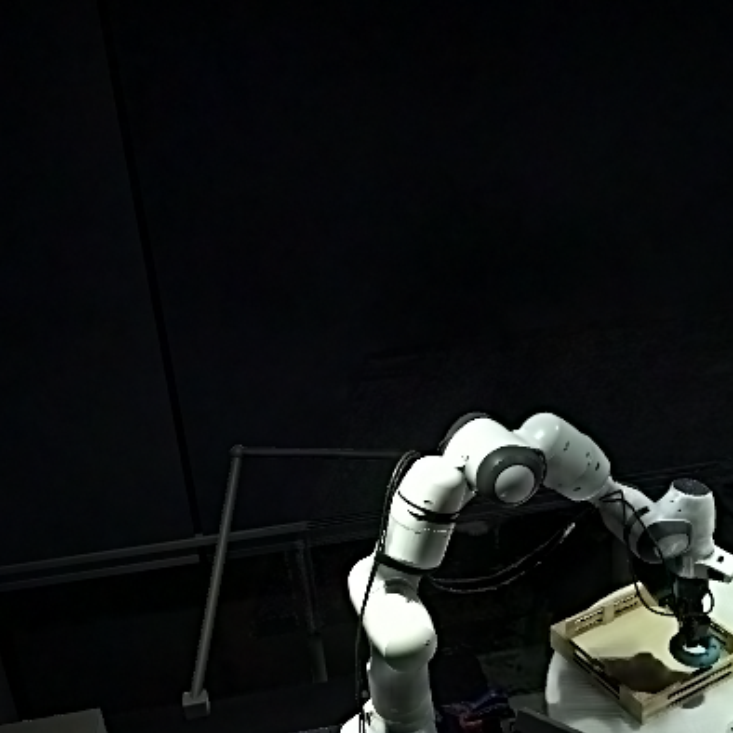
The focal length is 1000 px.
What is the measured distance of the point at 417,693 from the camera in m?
1.783

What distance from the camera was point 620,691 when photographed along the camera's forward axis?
1.968 m

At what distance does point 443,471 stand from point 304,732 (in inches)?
28.15

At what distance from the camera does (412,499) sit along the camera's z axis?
1663 millimetres

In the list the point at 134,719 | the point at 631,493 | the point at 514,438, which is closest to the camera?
the point at 514,438

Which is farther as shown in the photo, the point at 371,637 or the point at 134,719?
the point at 134,719

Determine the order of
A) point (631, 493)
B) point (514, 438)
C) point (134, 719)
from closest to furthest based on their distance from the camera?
point (514, 438)
point (631, 493)
point (134, 719)

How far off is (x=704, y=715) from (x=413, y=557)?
72.8 cm

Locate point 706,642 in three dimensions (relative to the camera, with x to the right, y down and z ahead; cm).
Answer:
(66.9, 54.3, 197.7)

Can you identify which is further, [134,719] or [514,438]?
[134,719]

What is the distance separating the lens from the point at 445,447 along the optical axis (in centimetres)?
174.1

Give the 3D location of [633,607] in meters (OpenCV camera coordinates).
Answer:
(0.598, 0.539, 2.248)

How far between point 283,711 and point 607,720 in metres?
0.657

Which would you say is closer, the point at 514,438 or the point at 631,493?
the point at 514,438

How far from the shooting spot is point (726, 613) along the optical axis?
7.288ft

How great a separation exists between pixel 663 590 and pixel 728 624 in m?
0.416

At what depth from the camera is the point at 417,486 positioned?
1660 mm

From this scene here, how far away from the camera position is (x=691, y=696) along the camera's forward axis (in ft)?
6.499

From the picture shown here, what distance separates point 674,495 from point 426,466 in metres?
0.513

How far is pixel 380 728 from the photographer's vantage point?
181.5 cm

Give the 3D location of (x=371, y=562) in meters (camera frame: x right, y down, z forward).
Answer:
(0.009, 0.341, 1.748)

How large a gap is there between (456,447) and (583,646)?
0.708m

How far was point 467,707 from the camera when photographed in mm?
2019
